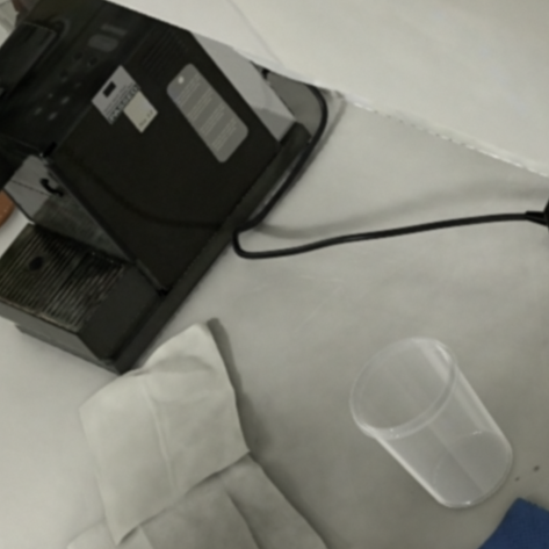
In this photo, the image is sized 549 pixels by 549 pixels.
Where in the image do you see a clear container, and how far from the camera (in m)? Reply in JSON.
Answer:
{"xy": [455, 445], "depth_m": 2.849}

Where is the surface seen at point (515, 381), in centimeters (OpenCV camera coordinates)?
(21.1, 9.3, 297.1)

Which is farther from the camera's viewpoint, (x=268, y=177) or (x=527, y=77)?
(x=268, y=177)

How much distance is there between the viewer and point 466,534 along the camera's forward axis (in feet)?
9.478

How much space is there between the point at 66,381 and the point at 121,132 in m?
0.272

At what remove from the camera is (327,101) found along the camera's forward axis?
334.3 centimetres

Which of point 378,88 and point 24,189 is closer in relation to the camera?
point 378,88

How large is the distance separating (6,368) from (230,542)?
42.3 centimetres

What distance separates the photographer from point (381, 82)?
2.227m

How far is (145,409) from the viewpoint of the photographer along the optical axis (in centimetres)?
319.4

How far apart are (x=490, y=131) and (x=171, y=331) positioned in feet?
3.686

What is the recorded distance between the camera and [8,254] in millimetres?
3319

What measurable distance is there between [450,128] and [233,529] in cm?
89.1

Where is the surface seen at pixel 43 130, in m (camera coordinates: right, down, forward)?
(-0.213, -0.133, 3.130)

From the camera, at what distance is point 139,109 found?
124.69 inches

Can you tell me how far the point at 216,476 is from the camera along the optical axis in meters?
3.076

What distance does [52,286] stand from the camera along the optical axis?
3.254 meters

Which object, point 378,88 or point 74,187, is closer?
point 378,88
